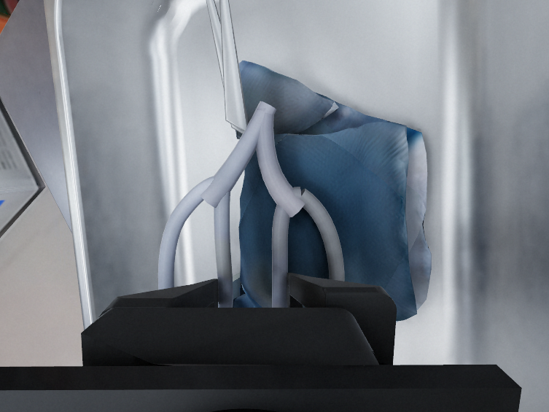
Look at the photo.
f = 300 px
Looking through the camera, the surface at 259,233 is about 18 cm away.
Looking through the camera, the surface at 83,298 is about 19 cm away.
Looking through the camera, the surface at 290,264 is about 18 cm away.
